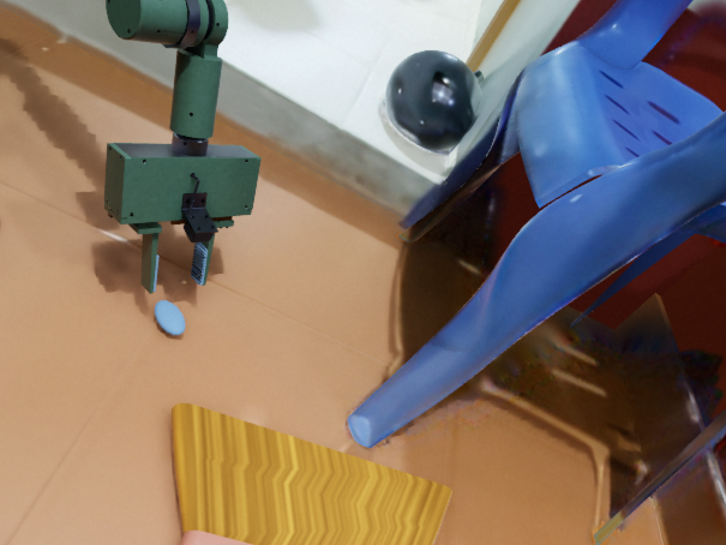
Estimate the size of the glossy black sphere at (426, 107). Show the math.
Actual size ≈ 17.5 cm
Endpoints: (410, 140), (452, 55)
Apparent size = √((452 - 410)² + (140 - 55)²) = 95 px
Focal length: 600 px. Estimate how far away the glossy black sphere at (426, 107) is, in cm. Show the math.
Depth = focal length · actual size / apparent size = 600 · 17.5 / 95 = 110.5 cm
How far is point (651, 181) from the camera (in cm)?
49.9
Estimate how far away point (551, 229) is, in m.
0.535
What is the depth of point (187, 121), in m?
0.607
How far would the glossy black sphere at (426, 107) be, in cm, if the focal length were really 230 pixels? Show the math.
Depth = focal length · actual size / apparent size = 230 · 17.5 / 95 = 42.4 cm
